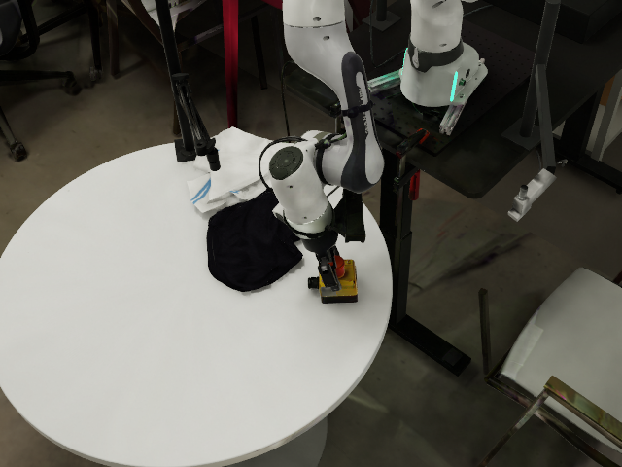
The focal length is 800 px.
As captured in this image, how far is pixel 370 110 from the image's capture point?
1449 millimetres

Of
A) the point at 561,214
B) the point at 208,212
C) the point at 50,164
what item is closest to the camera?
the point at 208,212

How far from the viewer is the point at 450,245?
8.918 ft

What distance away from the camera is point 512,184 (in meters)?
2.892

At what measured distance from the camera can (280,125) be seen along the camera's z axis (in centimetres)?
314.6

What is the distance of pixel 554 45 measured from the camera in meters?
2.050

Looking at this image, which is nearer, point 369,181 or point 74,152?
point 369,181

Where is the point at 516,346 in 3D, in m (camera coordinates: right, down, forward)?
(0.507, 0.279, 1.973)

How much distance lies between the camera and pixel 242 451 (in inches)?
59.11

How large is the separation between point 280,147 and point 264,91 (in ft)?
4.325

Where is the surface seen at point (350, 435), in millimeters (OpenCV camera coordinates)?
(112, 575, 2281)

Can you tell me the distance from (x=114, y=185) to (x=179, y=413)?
2.198 ft

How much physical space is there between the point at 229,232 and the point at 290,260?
0.539ft

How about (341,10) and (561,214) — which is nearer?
(341,10)

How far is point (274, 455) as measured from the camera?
2.240 meters

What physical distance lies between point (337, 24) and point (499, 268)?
1.464 metres

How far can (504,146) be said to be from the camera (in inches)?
71.34
